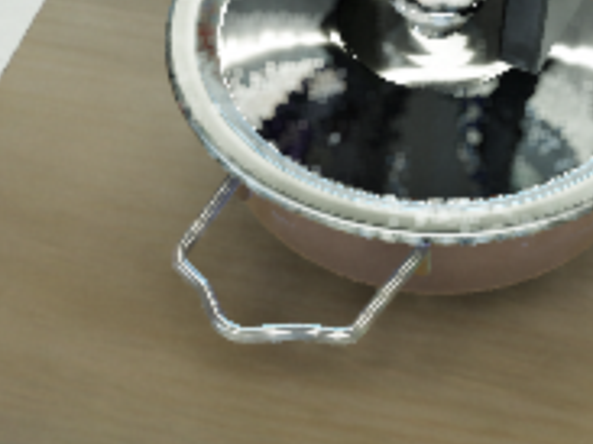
The real-world distance between the spot at <280, 442> and the pot @ <533, 260> is approximately 5.5 centimeters.
Measured from the camera, the spot at <144, 166> sits behind the pot @ <533, 260> by 3.3 centimeters.
From the spot at <419, 277> to the spot at <43, 283> it is 7.1 centimeters.
A straight line from the spot at <30, 46> to the spot at <445, 17> would be 10.2 centimeters long.
The spot at <280, 442> has a depth from the camera of 19.0 centimeters.
Straight-line distance, the spot at <335, 419> to the spot at <144, 166>: 6.9 centimeters.
The z-distance from the camera to the spot at <30, 46> is 25.0 centimeters.
